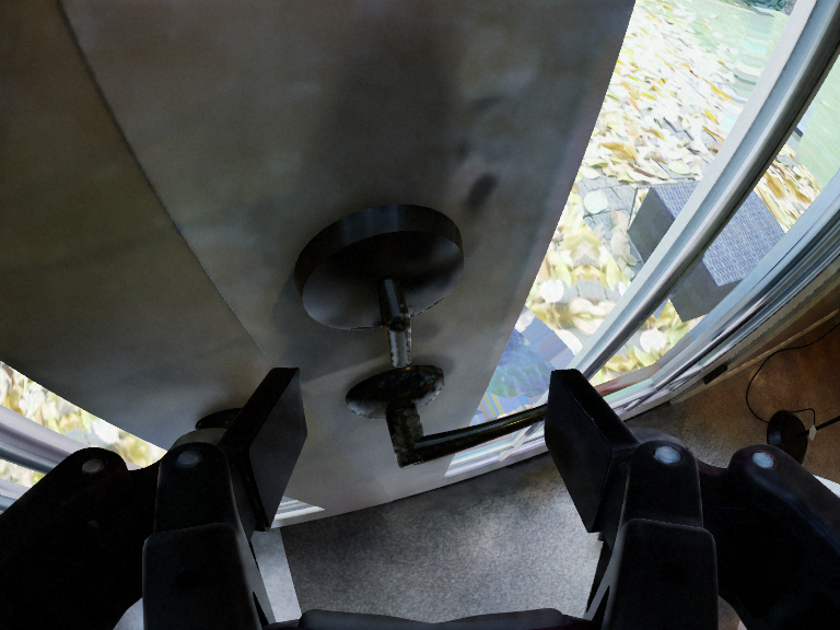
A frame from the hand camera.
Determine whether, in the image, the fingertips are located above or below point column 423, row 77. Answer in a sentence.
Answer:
In the image, the fingertips are below point column 423, row 77.
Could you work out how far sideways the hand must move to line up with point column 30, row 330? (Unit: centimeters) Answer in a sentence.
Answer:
With respect to the gripper tips, the lateral displacement of point column 30, row 330 is 16.0 centimeters left.
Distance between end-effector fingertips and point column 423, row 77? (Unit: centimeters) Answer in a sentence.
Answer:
The Euclidean distance from the gripper fingertips to point column 423, row 77 is 8.2 centimeters.
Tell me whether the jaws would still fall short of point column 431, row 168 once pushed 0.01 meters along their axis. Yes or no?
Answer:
yes
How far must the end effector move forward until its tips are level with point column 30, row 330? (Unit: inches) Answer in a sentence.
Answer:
Along the tool axis, point column 30, row 330 sits beyond the tool tip by 0.6 inches.
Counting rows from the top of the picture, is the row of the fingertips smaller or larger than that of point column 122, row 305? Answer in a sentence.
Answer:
The row number is larger for the fingertips.
